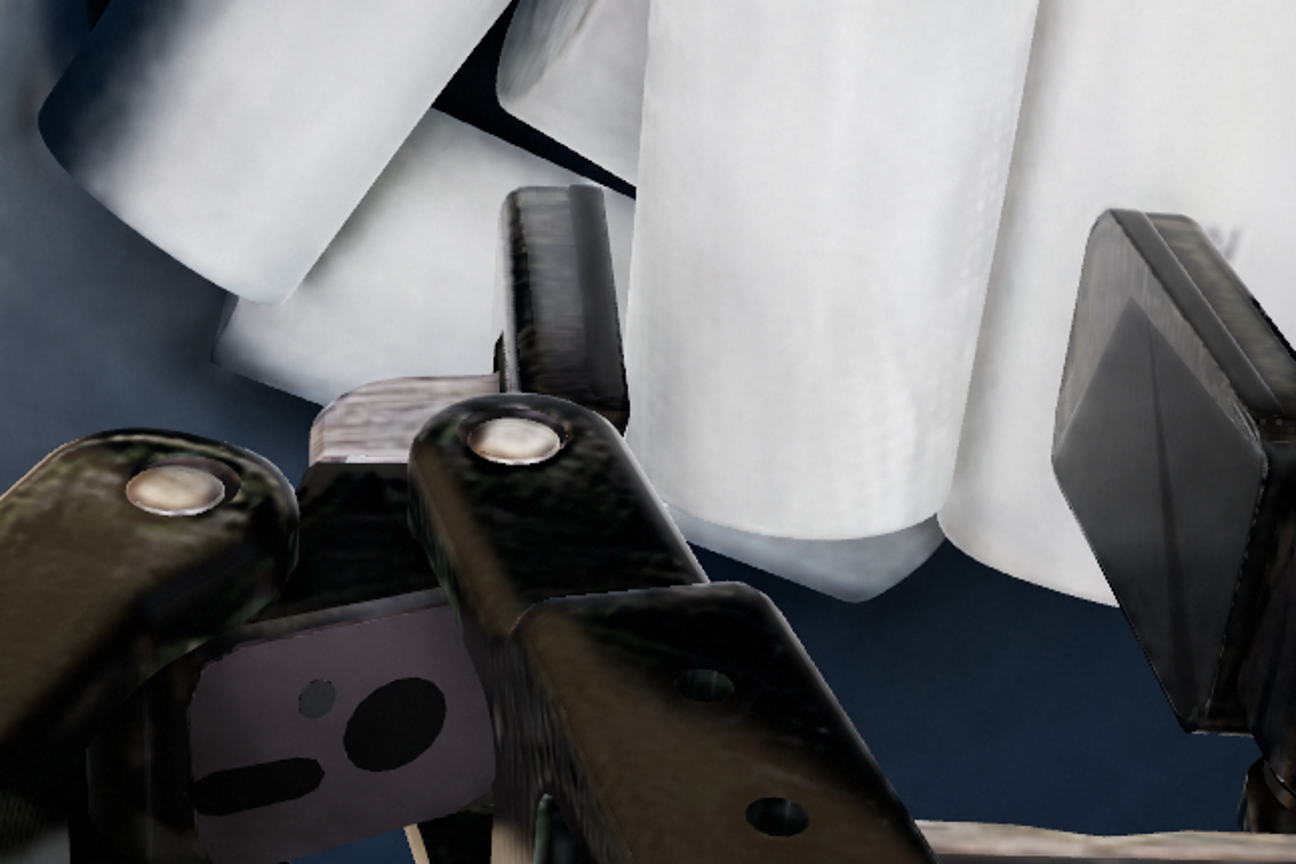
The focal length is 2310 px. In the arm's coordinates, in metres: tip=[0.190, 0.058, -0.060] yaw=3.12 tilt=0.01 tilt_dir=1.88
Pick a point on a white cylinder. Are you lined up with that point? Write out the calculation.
White cylinder: at (209, 123)
Going straight down, the gripper lands at: (794, 190)
Offset right in the image ≈ -0.049 m
Offset up in the image ≈ -0.002 m
Image right, in the arm's axes = (cos(yaw), sin(yaw)) = (cos(3.12), sin(3.12)) = (-1.000, 0.022)
Image up, in the arm's axes = (-sin(yaw), cos(yaw)) = (-0.022, -1.000)
Move = offset right × image right + offset up × image up = -0.049 × (-1.000, 0.022) + (-0.002) × (-0.022, -1.000) = (0.049, 0.001) m
Target = tip + move = (0.190, 0.058) + (0.049, 0.001) = (0.239, 0.059) m
Length of the move = √(0.049² + 0.001²) = 0.049 m
Lined up (within 0.02 m)? 0.049 ≥ 0.02, so no
